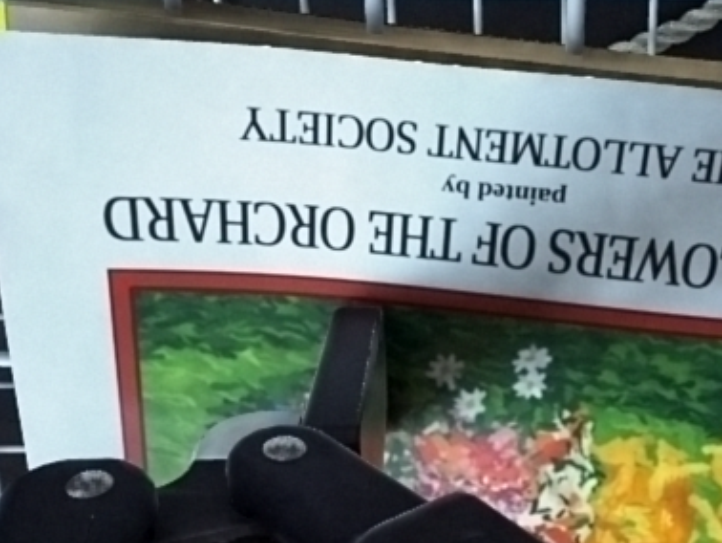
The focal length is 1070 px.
I want to know how far point x=274, y=375 is from the camera. I need it in cm. Tell me briefly.

Around 15.8 cm.

So how far away from us is point x=165, y=21 in this picture, in cm? Tell me briefly.

Its depth is about 14.5 cm.

Depth of point x=474, y=291 from the viewer, in cm? Tell me briefly.

Roughly 14.8 cm from the viewpoint.

What's the distance to point x=335, y=345 from the camera position, in cm? Tell me briefly.

Point x=335, y=345 sits about 13.9 cm away.

Find the distance between point x=25, y=245 and the camera. I need it in cm. Tell me briefly.

Around 14.9 cm.

Estimate the real-world distance between point x=486, y=335 and point x=56, y=134. I need it in cm. Tell me briefly.

About 6.2 cm, straight-line.

How far into the scene is point x=486, y=335, counting from the camera, in cm? Tell me briefly.

I'd estimate 15.1 cm.

